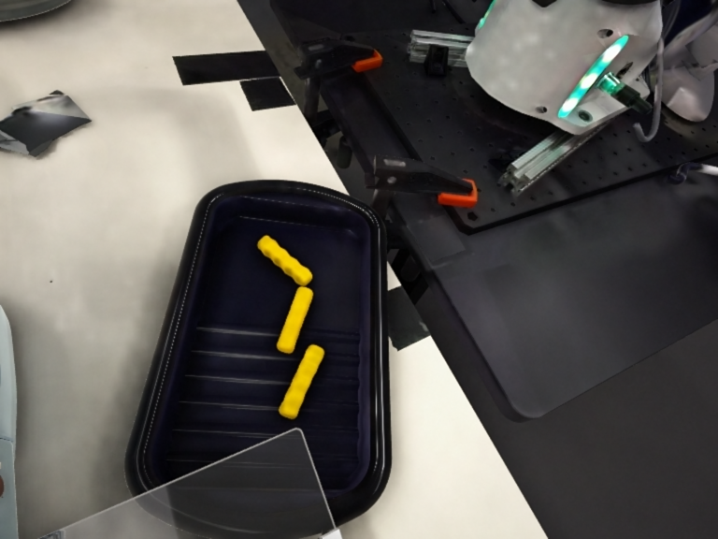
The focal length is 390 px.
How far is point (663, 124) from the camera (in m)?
0.511
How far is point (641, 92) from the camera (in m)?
0.449
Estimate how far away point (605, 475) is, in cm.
105.0
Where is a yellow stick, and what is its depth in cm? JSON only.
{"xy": [289, 409], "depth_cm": 25.9}
